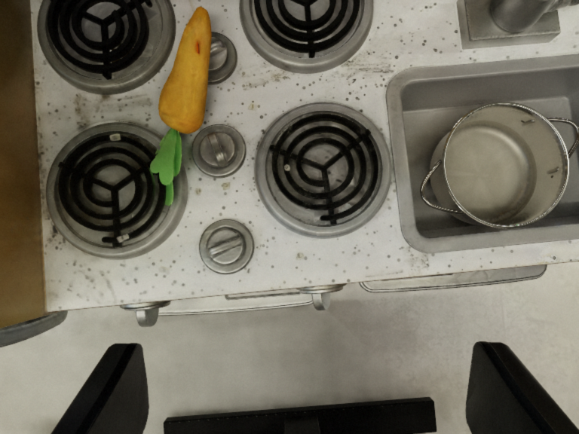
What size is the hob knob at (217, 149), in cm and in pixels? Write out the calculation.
Actual span ≈ 3.6 cm
Edge pixels: (199, 149), (235, 149)
Span in pixels = 235 - 199 = 36 px
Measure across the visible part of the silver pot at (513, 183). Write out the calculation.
Actual span ≈ 13.1 cm
Edge pixels: (481, 225), (519, 104)
Span in pixels = √((519 - 481)² + (225 - 104)²) = 127 px
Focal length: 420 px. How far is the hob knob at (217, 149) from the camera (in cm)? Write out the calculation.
Distance = focal length · actual span / span in pixels = 420 · 3.6 / 36 = 42.0 cm
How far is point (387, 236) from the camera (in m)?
0.41
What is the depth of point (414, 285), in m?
0.54
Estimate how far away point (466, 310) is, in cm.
97.2
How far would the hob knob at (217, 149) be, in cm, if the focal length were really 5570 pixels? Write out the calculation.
Distance = focal length · actual span / span in pixels = 5570 · 3.6 / 36 = 557.0 cm
